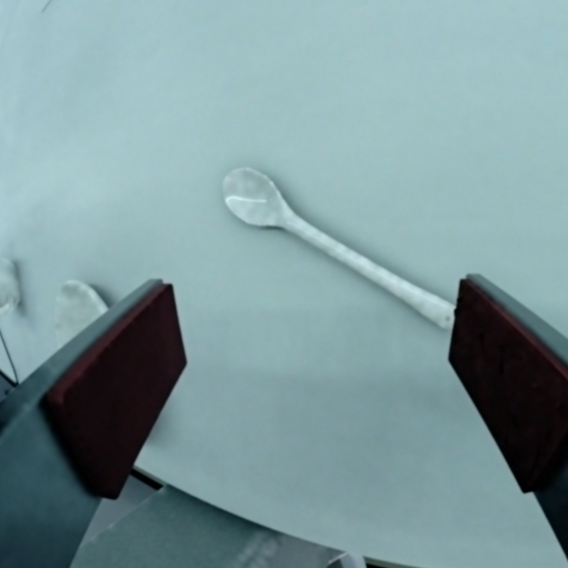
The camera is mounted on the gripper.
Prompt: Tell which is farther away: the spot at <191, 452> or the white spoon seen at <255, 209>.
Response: the spot at <191, 452>

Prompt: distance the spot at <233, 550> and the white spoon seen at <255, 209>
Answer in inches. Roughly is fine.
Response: 9 inches

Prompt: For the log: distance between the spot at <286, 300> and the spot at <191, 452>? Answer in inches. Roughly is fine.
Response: 6 inches

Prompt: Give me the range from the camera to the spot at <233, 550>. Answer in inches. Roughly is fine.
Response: 8 inches

